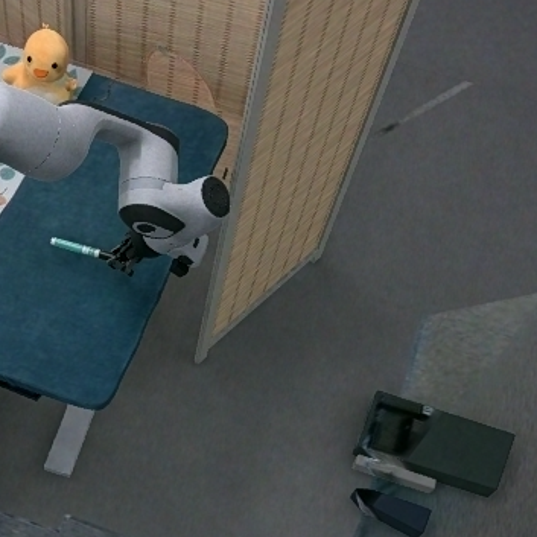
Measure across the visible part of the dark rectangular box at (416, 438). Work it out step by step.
Physical span ≈ 37.6 cm
Endpoints: (363, 421), (504, 467)
Span in pixels = √((504 − 363)² + (467 − 421)²) = 148 px
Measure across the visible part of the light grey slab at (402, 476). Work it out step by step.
Physical span ≈ 21.3 cm
Endpoints: (354, 461), (435, 487)
Span in pixels = √((435 − 354)² + (487 − 461)²) = 85 px
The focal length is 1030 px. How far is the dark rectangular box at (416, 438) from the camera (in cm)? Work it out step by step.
Distance from the camera = focal length × physical span ÷ span in pixels = 1030 × 37.6 ÷ 148 = 261.7 cm
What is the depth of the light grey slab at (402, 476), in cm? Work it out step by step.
Distance from the camera = focal length × physical span ÷ span in pixels = 1030 × 21.3 ÷ 85 = 258.1 cm
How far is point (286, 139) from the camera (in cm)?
206.9
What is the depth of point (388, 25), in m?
2.03
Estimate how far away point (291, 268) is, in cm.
283.3
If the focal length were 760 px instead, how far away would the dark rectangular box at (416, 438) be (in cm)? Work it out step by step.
Distance from the camera = focal length × physical span ÷ span in pixels = 760 × 37.6 ÷ 148 = 193.1 cm
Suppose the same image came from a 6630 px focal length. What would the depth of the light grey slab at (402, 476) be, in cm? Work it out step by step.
Distance from the camera = focal length × physical span ÷ span in pixels = 6630 × 21.3 ÷ 85 = 1661.4 cm
